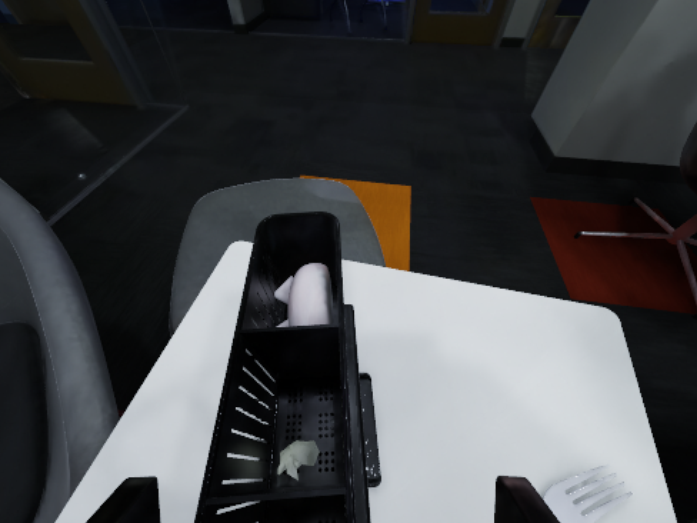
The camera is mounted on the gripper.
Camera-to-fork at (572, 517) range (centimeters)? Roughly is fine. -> 19
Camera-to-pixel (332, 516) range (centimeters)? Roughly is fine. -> 18
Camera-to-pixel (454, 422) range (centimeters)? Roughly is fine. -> 23
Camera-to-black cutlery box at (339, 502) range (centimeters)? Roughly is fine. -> 18
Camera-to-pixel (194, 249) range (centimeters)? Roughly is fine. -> 67
